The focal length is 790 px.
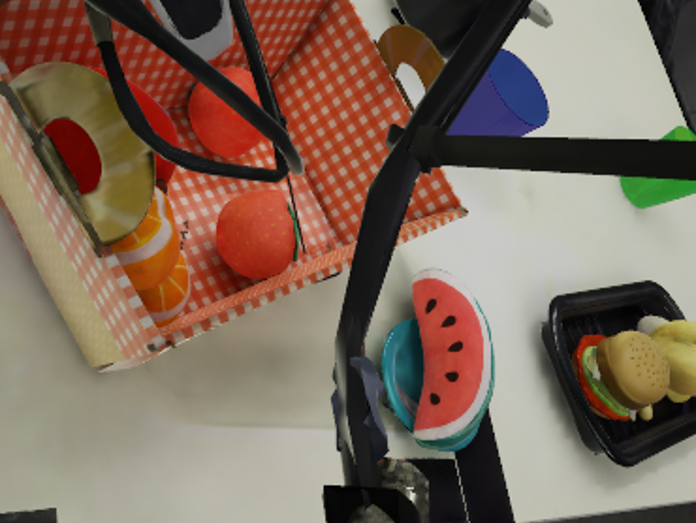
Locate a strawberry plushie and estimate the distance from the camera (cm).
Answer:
[264, 228], 45.7 cm

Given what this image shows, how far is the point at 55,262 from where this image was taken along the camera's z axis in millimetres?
381

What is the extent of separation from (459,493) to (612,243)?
415 millimetres

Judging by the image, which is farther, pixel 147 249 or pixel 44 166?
pixel 147 249

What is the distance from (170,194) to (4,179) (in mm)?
111

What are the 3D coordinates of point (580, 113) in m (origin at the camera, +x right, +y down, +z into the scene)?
(0.272, -0.173, 0.944)

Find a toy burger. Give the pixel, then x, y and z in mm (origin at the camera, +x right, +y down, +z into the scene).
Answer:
(621,384), at (226, 102, 656)

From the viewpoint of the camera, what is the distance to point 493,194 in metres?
0.74

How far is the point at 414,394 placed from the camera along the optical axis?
0.56m

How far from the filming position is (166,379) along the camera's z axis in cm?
43.4

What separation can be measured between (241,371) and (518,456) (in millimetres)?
253

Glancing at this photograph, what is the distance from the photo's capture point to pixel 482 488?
565 millimetres

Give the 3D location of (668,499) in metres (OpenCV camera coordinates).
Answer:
(0.292, 0.217, 0.721)

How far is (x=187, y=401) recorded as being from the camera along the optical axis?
17.19 inches

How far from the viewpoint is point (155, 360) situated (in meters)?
0.43

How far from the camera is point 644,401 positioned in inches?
25.95

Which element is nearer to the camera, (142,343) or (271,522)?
(142,343)

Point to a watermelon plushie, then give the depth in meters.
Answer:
(461, 356), 0.530 meters

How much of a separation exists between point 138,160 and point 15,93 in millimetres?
60
